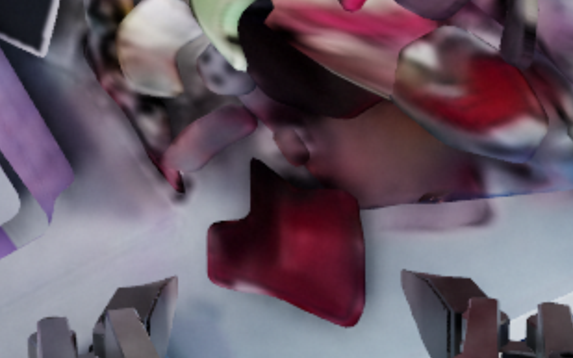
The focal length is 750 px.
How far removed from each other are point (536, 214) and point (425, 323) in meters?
0.10

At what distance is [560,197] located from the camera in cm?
28.0

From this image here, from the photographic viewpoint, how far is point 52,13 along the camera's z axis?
0.811 feet

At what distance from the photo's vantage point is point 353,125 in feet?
0.88

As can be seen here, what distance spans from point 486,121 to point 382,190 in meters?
0.06

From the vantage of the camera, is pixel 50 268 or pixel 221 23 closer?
pixel 221 23

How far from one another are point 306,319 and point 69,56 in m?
0.13

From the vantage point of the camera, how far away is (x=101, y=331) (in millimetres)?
159

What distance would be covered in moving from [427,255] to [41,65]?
0.16 meters

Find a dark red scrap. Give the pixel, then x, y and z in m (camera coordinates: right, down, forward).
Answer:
[290, 240], at (0.001, 0.022, 0.273)

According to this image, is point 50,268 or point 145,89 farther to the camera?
point 50,268

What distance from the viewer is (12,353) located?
0.955 ft

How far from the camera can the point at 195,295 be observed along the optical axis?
0.29 metres

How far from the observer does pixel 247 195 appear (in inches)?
10.86

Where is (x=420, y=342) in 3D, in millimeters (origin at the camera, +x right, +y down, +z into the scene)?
(52, 63, 295)

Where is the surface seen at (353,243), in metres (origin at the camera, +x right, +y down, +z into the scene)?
(0.024, 0.023, 0.272)

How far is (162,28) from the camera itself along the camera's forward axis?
9.73 inches

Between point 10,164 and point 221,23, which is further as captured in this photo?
point 10,164
